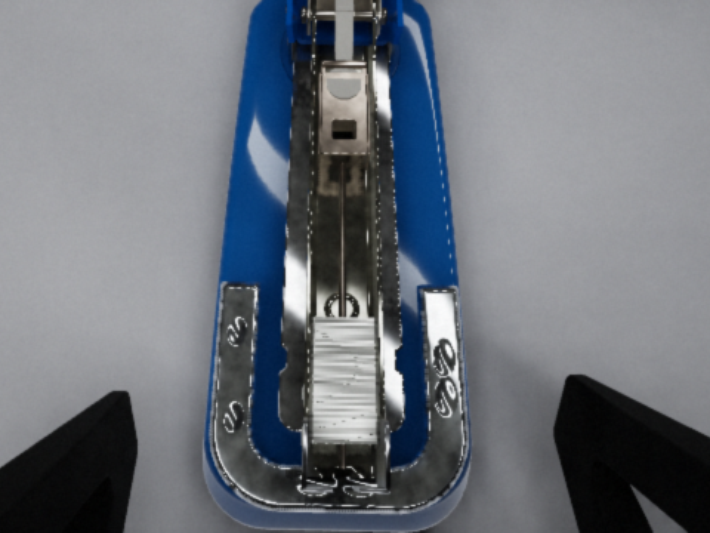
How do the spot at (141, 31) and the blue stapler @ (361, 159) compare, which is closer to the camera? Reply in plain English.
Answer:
Of the spot at (141, 31) and the blue stapler @ (361, 159), the camera is closer to the blue stapler @ (361, 159).
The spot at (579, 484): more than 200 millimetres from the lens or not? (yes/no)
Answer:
No
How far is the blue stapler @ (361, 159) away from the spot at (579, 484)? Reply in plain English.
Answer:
The 3D distance between the blue stapler @ (361, 159) and the spot at (579, 484) comes to 78 millimetres.
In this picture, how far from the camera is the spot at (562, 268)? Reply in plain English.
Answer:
The camera is separated from the spot at (562, 268) by 161 millimetres.
